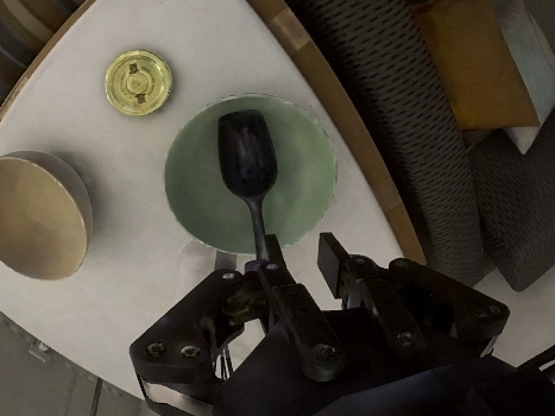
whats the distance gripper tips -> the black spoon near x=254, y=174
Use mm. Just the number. 138
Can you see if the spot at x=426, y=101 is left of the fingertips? no
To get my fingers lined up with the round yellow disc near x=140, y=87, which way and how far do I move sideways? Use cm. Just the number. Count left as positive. +12.3
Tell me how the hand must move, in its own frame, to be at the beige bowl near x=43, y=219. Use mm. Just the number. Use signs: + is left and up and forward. +275, -32, +161
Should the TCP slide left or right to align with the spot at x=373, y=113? right
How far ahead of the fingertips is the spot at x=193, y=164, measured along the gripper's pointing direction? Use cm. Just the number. 14.5
